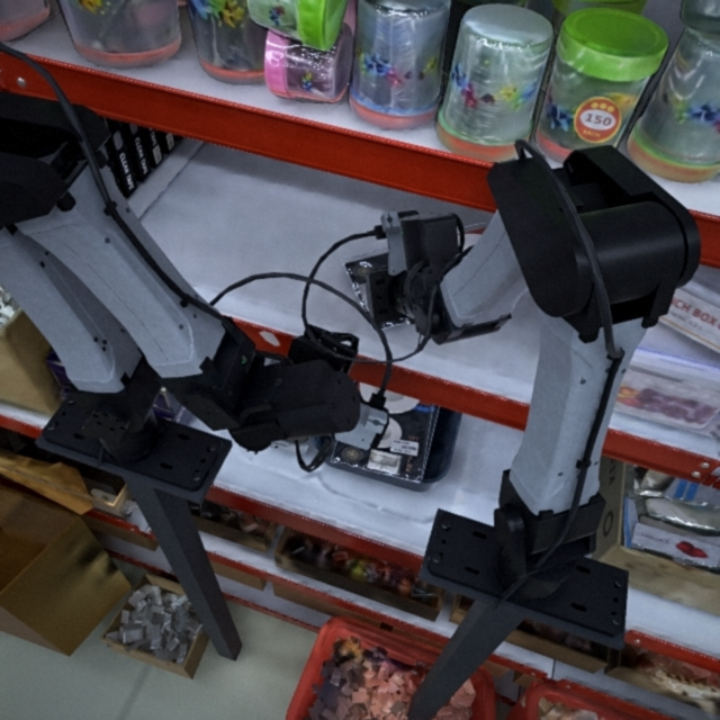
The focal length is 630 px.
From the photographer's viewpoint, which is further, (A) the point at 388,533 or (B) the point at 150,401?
(A) the point at 388,533

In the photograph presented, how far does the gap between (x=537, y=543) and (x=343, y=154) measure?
0.390m

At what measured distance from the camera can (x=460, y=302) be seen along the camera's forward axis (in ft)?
1.942

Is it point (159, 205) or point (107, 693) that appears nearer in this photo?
point (159, 205)

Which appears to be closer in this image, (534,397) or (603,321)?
(603,321)

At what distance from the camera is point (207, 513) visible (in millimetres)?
1308

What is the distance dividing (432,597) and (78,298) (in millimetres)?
982

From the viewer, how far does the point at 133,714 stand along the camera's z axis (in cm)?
143.7

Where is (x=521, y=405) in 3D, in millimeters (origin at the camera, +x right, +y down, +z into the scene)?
(200, 56, 773)

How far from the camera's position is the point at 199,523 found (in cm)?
131.4

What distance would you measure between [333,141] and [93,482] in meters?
0.961

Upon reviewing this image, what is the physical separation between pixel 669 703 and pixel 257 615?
936 millimetres

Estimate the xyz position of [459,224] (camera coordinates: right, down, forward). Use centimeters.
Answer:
(11.4, -15.6, 71.8)

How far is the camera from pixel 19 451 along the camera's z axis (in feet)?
4.189

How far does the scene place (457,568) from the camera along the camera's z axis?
2.116ft

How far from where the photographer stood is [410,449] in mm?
1029

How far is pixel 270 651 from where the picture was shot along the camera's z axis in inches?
60.33
